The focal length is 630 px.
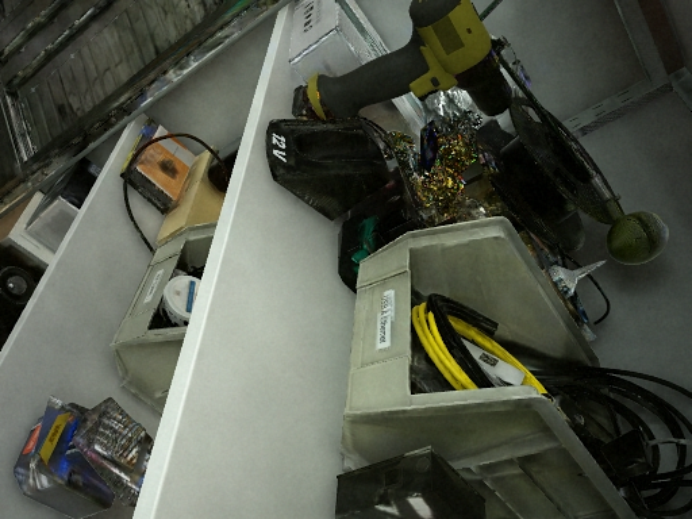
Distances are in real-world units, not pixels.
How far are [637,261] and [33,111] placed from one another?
0.974 metres

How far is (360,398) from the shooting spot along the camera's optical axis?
1.557 feet

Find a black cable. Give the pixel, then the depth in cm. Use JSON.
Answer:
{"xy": [630, 450], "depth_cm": 48.0}

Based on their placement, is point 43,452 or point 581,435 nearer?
point 581,435

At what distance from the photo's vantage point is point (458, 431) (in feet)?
1.556

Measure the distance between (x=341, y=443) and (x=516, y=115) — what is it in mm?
437

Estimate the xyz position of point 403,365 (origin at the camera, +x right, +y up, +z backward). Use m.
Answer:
(0.044, -0.081, -0.478)

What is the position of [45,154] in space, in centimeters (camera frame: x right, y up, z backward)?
(-49.9, 17.4, -103.7)

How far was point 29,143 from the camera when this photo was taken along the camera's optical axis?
1.074 m

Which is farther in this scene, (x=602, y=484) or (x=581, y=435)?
(x=581, y=435)

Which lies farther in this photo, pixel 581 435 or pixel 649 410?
pixel 649 410

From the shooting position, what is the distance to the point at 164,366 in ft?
2.447

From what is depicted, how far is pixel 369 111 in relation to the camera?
0.786 metres

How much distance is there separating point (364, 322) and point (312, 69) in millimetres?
354

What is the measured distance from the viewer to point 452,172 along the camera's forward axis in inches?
25.57

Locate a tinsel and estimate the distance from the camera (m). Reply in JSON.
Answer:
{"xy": [422, 169], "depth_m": 0.712}

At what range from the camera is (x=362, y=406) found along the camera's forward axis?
1.535ft

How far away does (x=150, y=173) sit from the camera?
3.060 ft

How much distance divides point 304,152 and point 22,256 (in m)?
0.631
